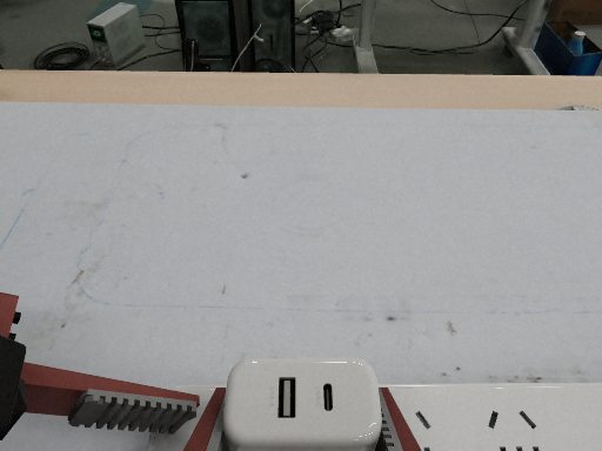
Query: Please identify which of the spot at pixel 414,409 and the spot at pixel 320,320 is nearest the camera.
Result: spot at pixel 414,409
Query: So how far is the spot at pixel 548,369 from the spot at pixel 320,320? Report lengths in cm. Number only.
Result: 11.6
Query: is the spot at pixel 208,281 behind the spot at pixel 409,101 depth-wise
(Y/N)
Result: N
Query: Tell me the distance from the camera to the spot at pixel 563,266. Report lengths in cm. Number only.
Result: 28.8
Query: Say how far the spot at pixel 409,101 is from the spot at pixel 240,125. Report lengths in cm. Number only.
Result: 16.5
